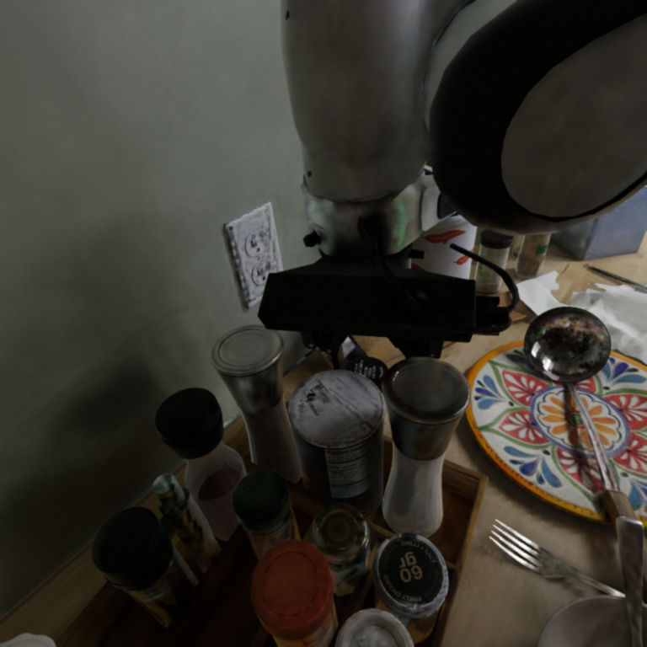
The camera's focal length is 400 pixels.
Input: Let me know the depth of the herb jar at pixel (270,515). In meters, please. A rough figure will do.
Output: Approx. 0.32 metres
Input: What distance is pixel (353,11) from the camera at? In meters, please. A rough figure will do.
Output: Approx. 0.20 metres
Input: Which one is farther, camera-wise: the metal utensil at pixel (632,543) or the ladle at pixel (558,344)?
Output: The ladle
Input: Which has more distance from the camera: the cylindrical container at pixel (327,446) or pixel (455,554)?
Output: Pixel (455,554)
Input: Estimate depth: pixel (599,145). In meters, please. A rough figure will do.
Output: Approx. 0.15 metres
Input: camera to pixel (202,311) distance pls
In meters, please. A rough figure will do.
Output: Approx. 0.45 metres
